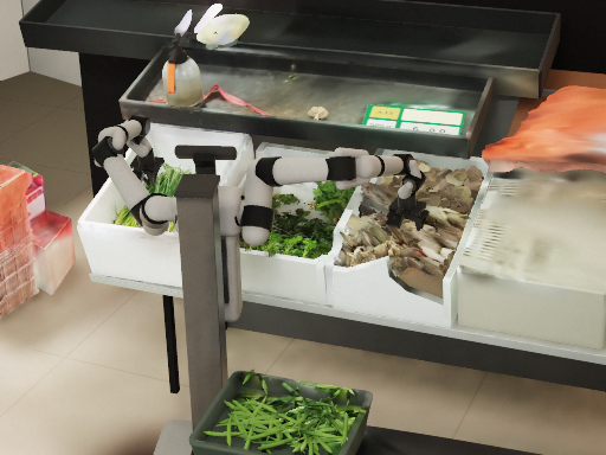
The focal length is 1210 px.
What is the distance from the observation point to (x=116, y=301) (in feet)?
17.23

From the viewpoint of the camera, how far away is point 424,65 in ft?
13.62

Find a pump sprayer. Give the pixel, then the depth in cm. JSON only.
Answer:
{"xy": [180, 79], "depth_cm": 409.7}

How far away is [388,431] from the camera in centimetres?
336.3

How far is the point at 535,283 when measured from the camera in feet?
11.52

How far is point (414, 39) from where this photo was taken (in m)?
4.41

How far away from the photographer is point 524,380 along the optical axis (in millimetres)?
4650

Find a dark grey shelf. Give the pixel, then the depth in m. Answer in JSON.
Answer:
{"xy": [394, 85], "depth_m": 4.184}

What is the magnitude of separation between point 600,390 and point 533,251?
46.89 inches

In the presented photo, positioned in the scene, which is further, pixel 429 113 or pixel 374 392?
pixel 374 392

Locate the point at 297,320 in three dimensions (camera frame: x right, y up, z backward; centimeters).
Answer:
(-2.2, -37.8, -490.9)

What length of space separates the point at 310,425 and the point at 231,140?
1.39 meters

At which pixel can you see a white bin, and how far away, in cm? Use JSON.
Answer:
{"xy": [260, 275], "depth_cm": 387.7}

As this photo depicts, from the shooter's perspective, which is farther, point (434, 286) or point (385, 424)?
point (385, 424)

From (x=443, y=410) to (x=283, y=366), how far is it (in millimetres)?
675

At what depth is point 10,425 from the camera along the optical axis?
14.578 feet

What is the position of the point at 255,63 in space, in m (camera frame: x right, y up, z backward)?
(-0.173, 0.591, -4.347)

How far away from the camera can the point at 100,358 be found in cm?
484.4

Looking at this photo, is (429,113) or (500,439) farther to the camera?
(500,439)

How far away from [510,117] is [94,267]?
1.53 m
